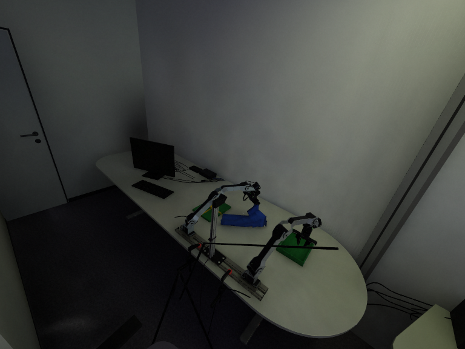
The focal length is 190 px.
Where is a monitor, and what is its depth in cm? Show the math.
Pixel: (163, 159)
Edges: (147, 178), (155, 141)
Apparent size = √((155 - 147)² + (178 - 141)²) = 38 px
Real size ≈ 44.7 cm
Depth = focal length × real size / apparent size = 190 × 44.7 / 38 = 223.5 cm
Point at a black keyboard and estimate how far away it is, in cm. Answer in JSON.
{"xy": [146, 186], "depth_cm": 200.9}
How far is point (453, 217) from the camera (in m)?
1.060
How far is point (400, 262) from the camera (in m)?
1.287
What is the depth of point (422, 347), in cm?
98.7
